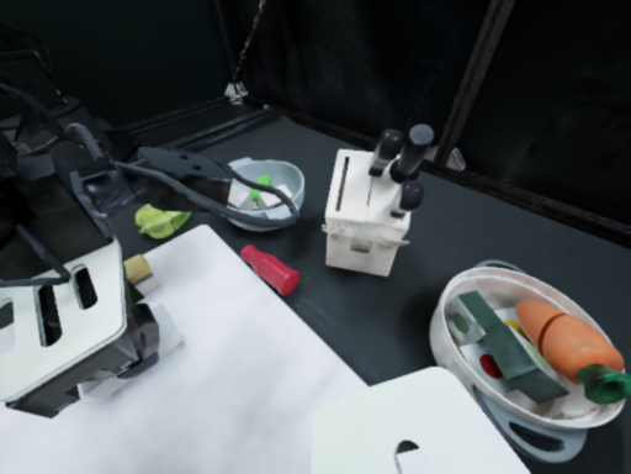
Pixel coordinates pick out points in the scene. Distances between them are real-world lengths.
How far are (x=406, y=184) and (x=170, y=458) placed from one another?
25.2 cm

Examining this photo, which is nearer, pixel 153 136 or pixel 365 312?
pixel 365 312

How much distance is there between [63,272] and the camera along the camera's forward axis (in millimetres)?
109

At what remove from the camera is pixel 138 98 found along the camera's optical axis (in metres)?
0.558

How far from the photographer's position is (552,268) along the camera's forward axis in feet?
0.954

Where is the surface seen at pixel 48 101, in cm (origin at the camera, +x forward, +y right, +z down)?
(35.4, -39.0, -19.7)

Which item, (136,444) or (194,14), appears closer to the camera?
(136,444)

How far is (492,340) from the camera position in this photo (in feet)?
0.614

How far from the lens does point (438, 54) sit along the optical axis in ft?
1.157

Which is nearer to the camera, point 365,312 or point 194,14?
point 365,312

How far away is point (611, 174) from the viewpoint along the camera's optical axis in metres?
0.302

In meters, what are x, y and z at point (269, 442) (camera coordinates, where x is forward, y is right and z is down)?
(0.181, -0.034, 0.153)

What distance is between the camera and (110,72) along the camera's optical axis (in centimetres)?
50.4

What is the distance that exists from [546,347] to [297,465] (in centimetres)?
19.8

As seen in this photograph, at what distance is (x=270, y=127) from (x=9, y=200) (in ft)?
1.745

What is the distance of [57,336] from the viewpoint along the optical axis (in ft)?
0.402

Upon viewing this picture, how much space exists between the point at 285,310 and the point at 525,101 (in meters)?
0.403
